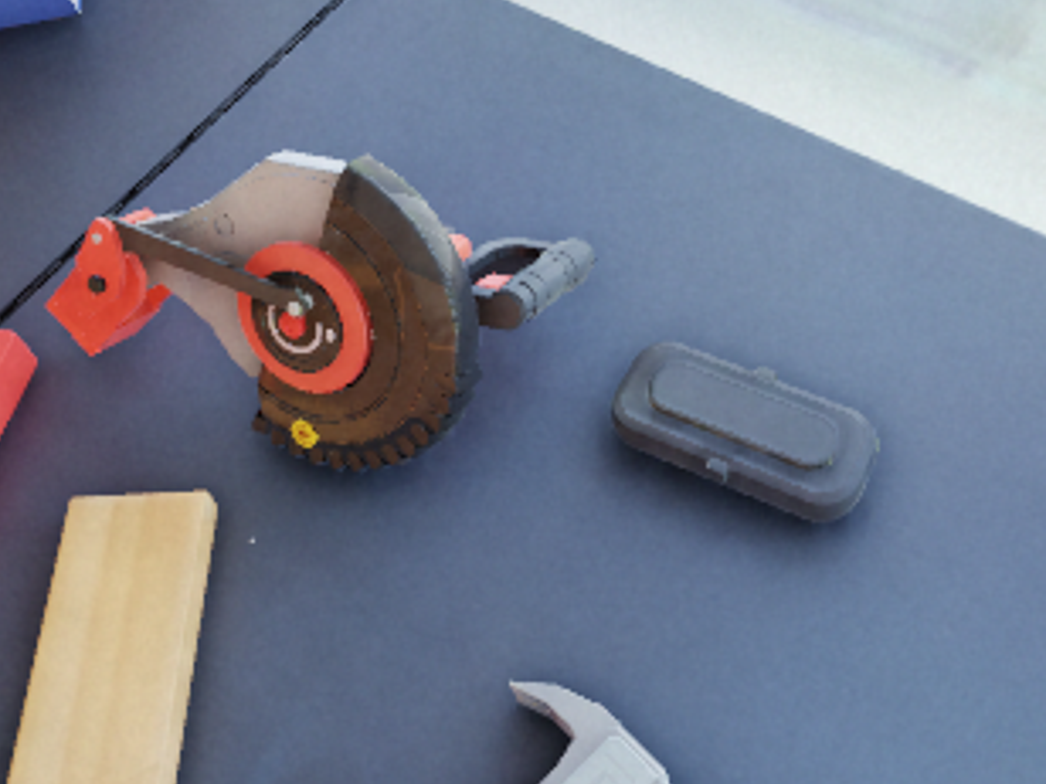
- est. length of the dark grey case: 111 mm
